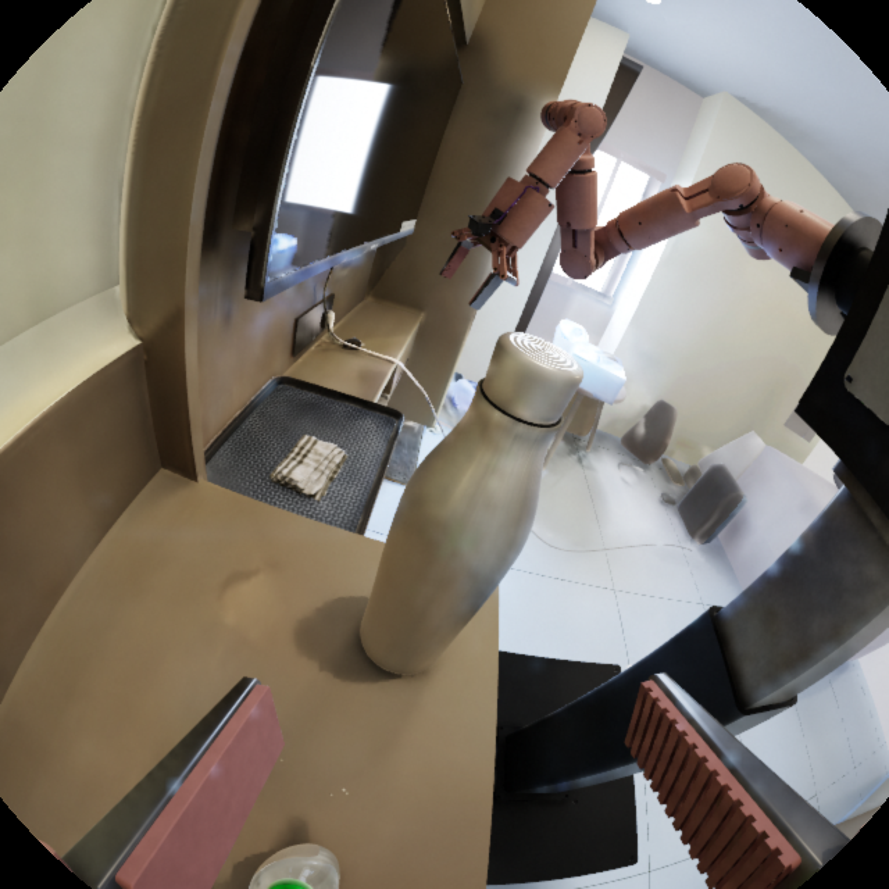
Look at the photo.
Operator: left/right distance from the fingertips to the steel water bottle at <434, 586>
Robot: left 0.9 centimeters
Operator: how far should the hand go to the side and up or down to be in front of pixel <857, 474>
[A] right 33.9 centimeters, then up 3.5 centimeters
[B] left 33.9 centimeters, then down 3.5 centimeters
[C] left 33.9 centimeters, then up 3.5 centimeters
[D] right 33.9 centimeters, then down 3.5 centimeters
Robot: [A]
Operator: What's the horizontal offset of pixel <472, 870> from the tool tip in this view?
[A] right 2.1 centimeters
[B] left 2.1 centimeters
Robot: [A]
Operator: How far must the end effector travel sideways and vertically to aim directly at pixel <828, 357>?
[A] right 36.7 centimeters, then down 14.2 centimeters
[B] right 36.7 centimeters, then up 14.2 centimeters
[C] left 36.7 centimeters, then up 14.2 centimeters
[D] left 36.7 centimeters, then down 14.2 centimeters
Robot: [B]
Operator: How much farther forward along the tool axis is the steel water bottle at <434, 586> than the fingertips?
[A] 70.8 centimeters
[B] 6.9 centimeters
[C] 32.6 centimeters
[D] 15.0 centimeters
Robot: [D]
